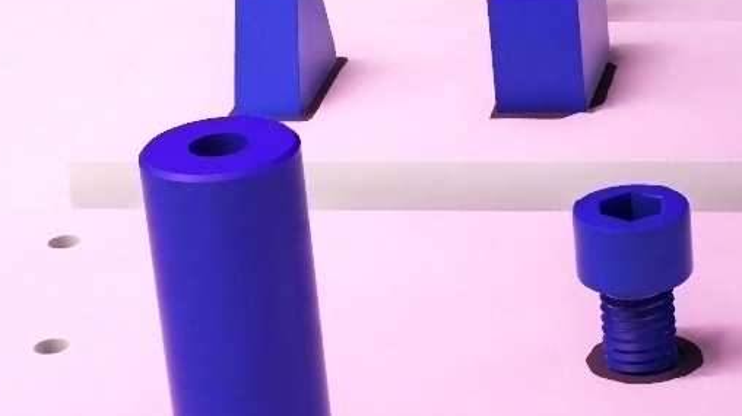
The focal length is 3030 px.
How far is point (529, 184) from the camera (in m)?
0.384
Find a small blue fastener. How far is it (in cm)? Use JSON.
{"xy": [655, 237], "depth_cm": 31.5}
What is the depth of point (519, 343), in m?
0.334
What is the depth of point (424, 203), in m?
0.389
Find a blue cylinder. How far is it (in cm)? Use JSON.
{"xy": [241, 406], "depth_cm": 29.0}
